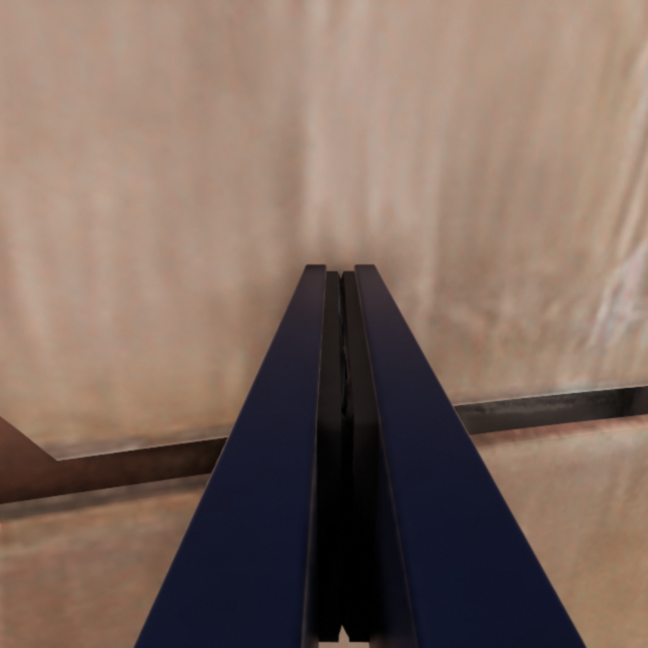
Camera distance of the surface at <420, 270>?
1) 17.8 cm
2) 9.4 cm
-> 2
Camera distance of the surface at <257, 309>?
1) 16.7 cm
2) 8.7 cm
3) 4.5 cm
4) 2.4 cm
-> 2
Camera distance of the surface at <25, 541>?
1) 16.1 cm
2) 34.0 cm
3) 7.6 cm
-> 3
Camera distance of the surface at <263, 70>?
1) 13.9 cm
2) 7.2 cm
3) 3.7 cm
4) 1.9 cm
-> 2
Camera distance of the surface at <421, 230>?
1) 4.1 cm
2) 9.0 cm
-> 2
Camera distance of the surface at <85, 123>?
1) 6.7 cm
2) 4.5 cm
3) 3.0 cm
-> 1
